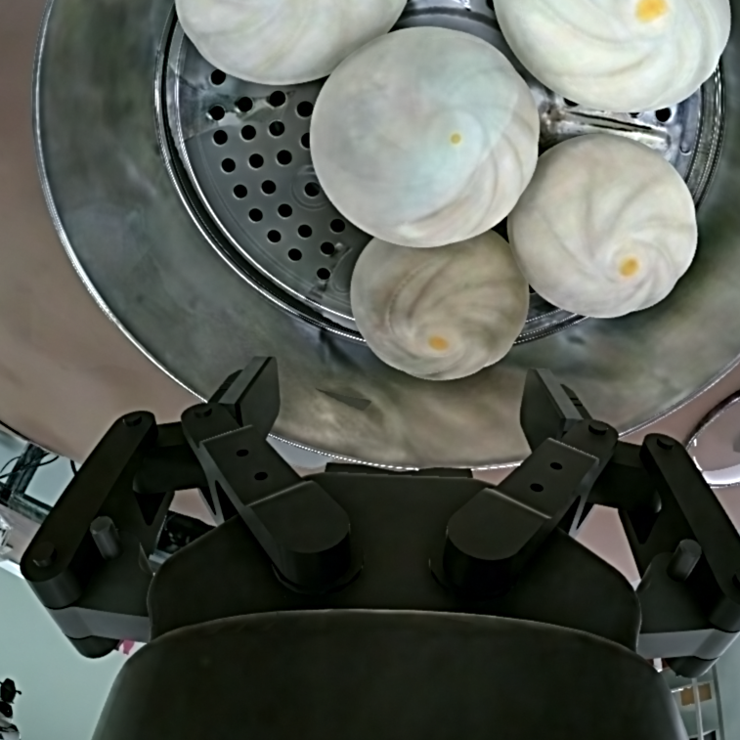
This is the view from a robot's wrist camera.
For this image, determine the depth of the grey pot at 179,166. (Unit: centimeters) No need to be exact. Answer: 18
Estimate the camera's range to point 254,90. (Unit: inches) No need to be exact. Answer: 6
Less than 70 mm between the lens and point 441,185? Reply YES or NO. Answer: NO
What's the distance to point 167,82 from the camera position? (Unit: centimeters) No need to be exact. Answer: 15
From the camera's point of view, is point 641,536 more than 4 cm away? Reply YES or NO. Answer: YES
